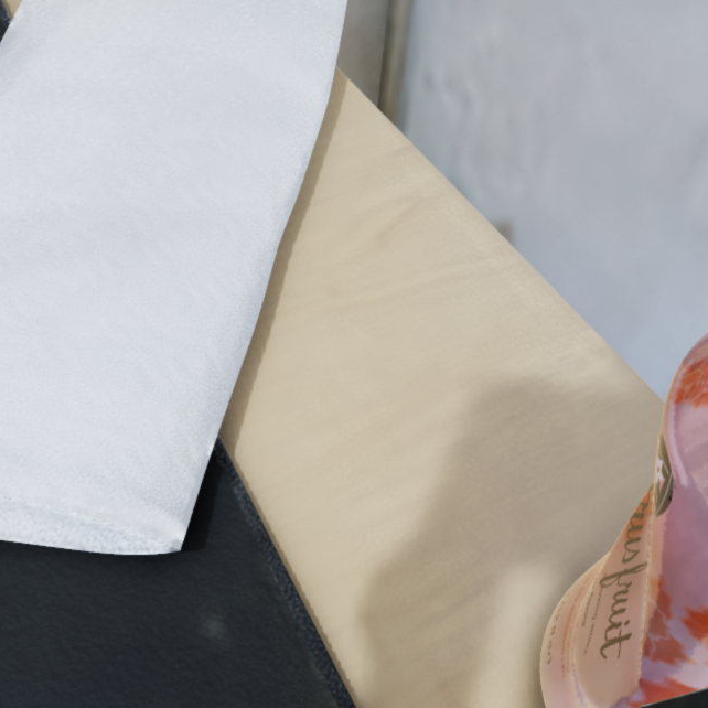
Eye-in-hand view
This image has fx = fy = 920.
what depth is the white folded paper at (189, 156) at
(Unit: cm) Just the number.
35.0
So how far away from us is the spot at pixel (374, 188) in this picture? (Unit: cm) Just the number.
35.8
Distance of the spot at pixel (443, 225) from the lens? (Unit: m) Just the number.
0.346
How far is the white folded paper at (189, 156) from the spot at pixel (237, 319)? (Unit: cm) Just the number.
8.8
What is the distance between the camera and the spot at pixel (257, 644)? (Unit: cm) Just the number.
22.8
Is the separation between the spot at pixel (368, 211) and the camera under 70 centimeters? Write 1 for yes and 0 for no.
1
